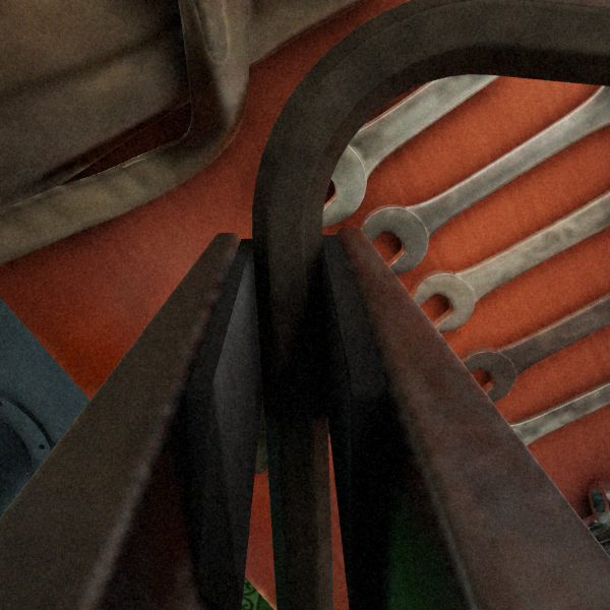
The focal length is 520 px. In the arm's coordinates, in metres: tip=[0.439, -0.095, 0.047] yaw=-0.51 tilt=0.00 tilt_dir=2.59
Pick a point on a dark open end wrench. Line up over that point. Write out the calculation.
Dark open end wrench: pixel (560, 329)
Going straight down, the gripper lands at: (292, 188)
Offset right in the image ≈ 0.122 m
Offset up in the image ≈ -0.069 m
Image right, in the arm's axes = (cos(yaw), sin(yaw)) = (cos(-0.51), sin(-0.51)) = (0.873, -0.488)
Image up, in the arm's axes = (-sin(yaw), cos(yaw)) = (0.488, 0.873)
Move = offset right × image right + offset up × image up = 0.122 × (0.873, -0.488) + (-0.069) × (0.488, 0.873) = (0.073, -0.120) m
New position = tip + move = (0.439, -0.095) + (0.073, -0.120) = (0.512, -0.215) m
Length of the move = √(0.073² + (-0.120)²) = 0.140 m
Already lined up (within 0.02 m)? 0.140 ≥ 0.02, so no
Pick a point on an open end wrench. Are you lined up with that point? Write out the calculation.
Open end wrench: pixel (494, 267)
Going straight down, the gripper lands at: (292, 188)
Offset right in the image ≈ 0.089 m
Offset up in the image ≈ -0.038 m
Image right, in the arm's axes = (cos(yaw), sin(yaw)) = (cos(-0.51), sin(-0.51)) = (0.873, -0.488)
Image up, in the arm's axes = (-sin(yaw), cos(yaw)) = (0.488, 0.873)
Move = offset right × image right + offset up × image up = 0.089 × (0.873, -0.488) + (-0.038) × (0.488, 0.873) = (0.059, -0.077) m
New position = tip + move = (0.439, -0.095) + (0.059, -0.077) = (0.498, -0.172) m
Length of the move = √(0.059² + (-0.077)²) = 0.097 m
Lined up (within 0.02 m)? 0.097 ≥ 0.02, so no
